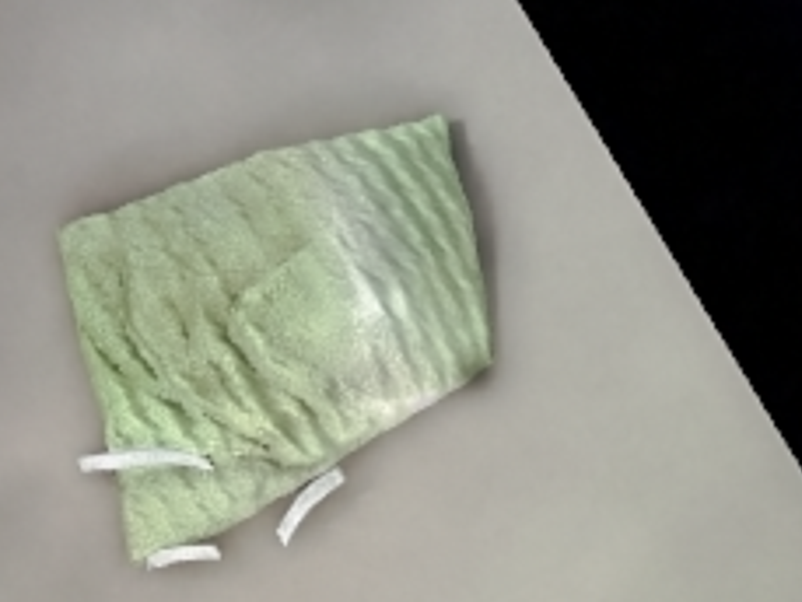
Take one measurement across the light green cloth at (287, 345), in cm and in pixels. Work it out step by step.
Real size ≈ 16.8 cm
Opposite edges: (94, 385), (486, 305)
Apparent size = sqrt((486 - 94)^2 + (385 - 305)^2) = 400 px
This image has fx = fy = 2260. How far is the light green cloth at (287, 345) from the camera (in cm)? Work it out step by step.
Depth = focal length * real size / apparent size = 2260 * 16.8 / 400 = 94.9 cm
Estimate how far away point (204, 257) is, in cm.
94.2
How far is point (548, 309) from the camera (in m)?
0.969
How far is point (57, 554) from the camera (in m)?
0.954
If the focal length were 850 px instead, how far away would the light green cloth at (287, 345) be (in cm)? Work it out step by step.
Depth = focal length * real size / apparent size = 850 * 16.8 / 400 = 35.7 cm
